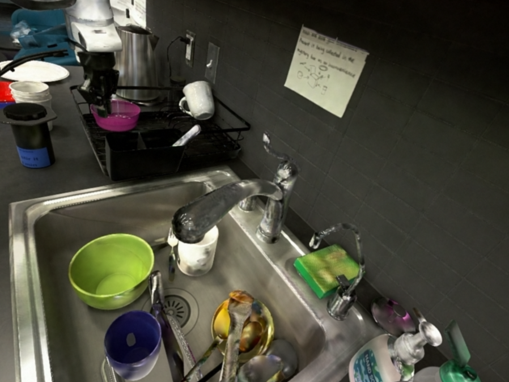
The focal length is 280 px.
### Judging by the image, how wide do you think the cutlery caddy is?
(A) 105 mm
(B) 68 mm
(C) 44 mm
A

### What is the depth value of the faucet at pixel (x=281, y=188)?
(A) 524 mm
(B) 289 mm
A

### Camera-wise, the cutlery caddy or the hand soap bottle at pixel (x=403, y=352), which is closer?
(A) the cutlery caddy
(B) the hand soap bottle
B

